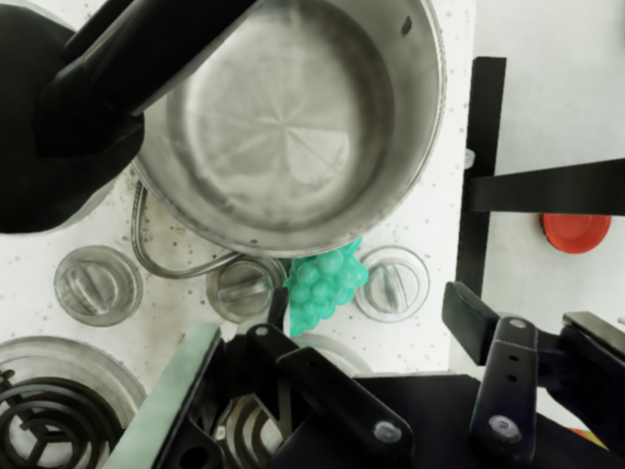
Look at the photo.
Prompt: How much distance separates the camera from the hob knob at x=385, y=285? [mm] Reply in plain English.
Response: Measured from the camera, the hob knob at x=385, y=285 is 208 millimetres away.

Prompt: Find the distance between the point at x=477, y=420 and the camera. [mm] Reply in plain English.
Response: The point at x=477, y=420 is at a depth of 69 millimetres.

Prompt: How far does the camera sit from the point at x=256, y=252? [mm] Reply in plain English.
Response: The estimated depth of the point at x=256, y=252 from the camera is 133 millimetres.

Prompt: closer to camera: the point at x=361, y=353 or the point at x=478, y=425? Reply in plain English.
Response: Between the point at x=361, y=353 and the point at x=478, y=425, the one more in the foreground is the point at x=478, y=425.

